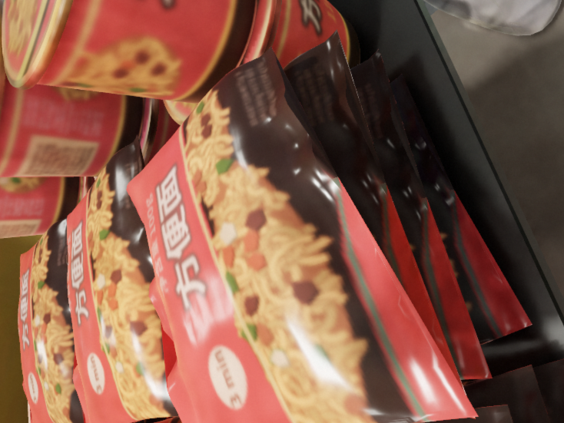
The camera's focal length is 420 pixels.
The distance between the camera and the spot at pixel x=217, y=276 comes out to 7.3 in.
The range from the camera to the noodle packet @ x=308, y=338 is 6.1 in.
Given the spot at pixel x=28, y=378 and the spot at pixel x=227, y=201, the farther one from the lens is the spot at pixel x=28, y=378.
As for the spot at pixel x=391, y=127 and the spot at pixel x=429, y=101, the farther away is the spot at pixel x=429, y=101.
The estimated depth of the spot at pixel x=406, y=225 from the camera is 8.8 in.
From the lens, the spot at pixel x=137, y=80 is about 9.2 in away.
